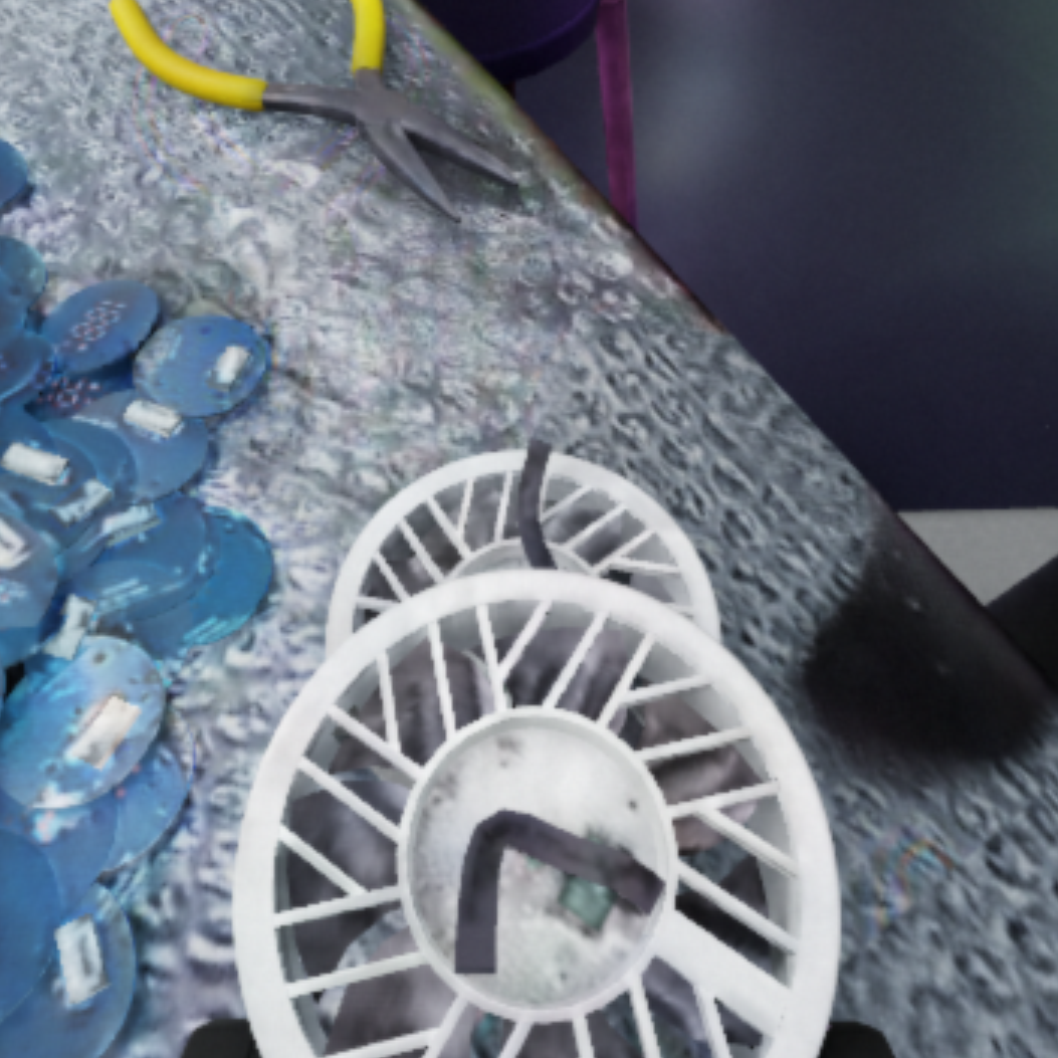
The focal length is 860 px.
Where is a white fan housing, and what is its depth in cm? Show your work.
Position in the image: (501, 833)
Endpoints: (235, 874), (837, 874)
Size in the image = 837 − 235 = 602 px
True size ≈ 7.5 cm
Distance = focal length × true size / size in the image = 860 × 7.5 / 602 = 10.7 cm
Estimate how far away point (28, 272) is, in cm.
23.8
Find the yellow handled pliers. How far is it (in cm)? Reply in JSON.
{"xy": [390, 140], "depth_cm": 26.2}
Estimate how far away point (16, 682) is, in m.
0.184
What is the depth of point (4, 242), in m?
0.243
